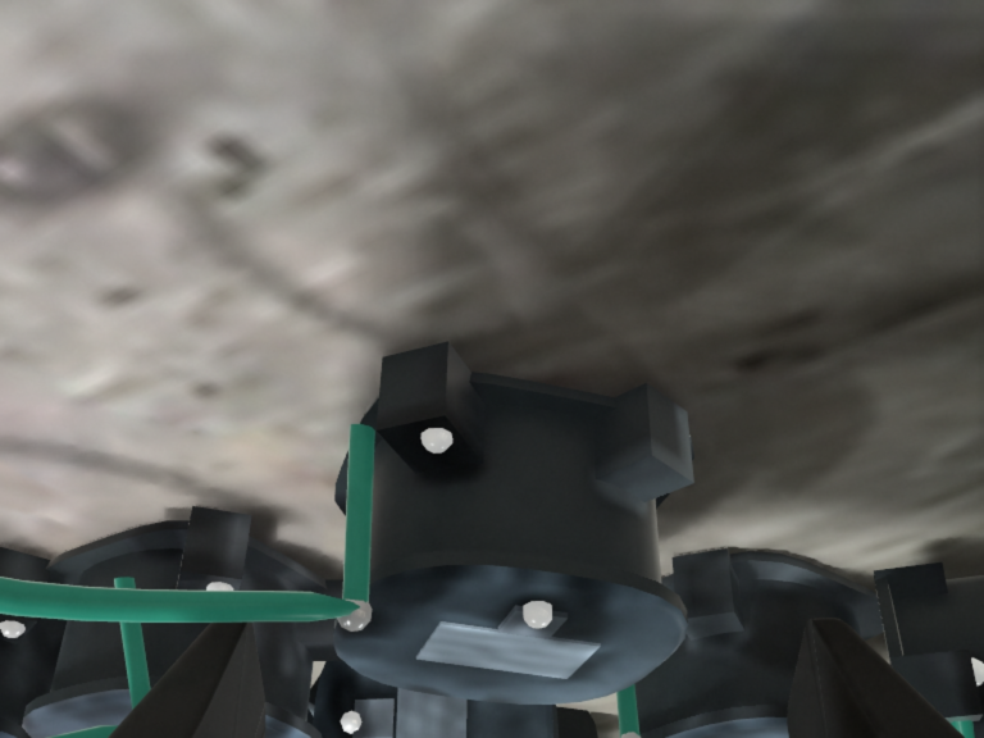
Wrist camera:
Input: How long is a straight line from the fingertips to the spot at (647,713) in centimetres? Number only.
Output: 4.6
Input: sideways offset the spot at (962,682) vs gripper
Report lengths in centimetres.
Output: 4.9 to the right
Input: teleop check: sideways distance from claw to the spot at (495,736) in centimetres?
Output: 0.3 to the left
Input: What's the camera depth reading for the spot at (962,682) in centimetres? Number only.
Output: 12.9
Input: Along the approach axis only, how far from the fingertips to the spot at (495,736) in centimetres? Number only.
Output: 2.6
